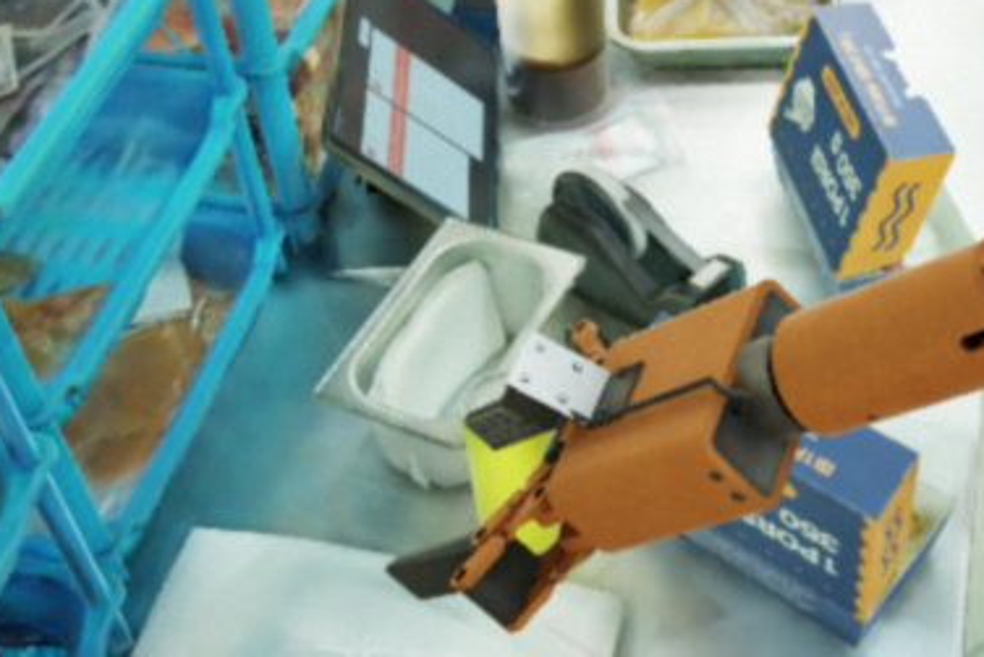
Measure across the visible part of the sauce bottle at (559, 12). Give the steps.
Physical size ≈ 8.4 cm
Opposite edges: (497, 15), (604, 10)
Size in pixels = sqrt((604 - 497)^2 + (15 - 10)^2) = 107 px
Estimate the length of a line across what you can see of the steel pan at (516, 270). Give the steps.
Physical size ≈ 17.2 cm
Opposite edges: (382, 451), (504, 231)
Size in pixels = sqrt((504 - 382)^2 + (451 - 231)^2) = 252 px
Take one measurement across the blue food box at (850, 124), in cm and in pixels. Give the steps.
Physical size ≈ 19.1 cm
Opposite edges: (807, 16), (903, 256)
Size in pixels = sqrt((903 - 807)^2 + (256 - 16)^2) = 258 px
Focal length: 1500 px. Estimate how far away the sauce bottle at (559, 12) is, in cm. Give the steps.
Depth = focal length * physical size / size in pixels = 1500 * 8.4 / 107 = 117.8 cm
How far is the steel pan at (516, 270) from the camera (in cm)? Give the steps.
Depth = focal length * physical size / size in pixels = 1500 * 17.2 / 252 = 102.4 cm
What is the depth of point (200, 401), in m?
1.00
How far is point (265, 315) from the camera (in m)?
1.11
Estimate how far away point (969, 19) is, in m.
1.31
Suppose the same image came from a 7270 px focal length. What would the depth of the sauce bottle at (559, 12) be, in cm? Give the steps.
Depth = focal length * physical size / size in pixels = 7270 * 8.4 / 107 = 570.7 cm
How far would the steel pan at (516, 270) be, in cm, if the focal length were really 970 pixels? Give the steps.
Depth = focal length * physical size / size in pixels = 970 * 17.2 / 252 = 66.2 cm
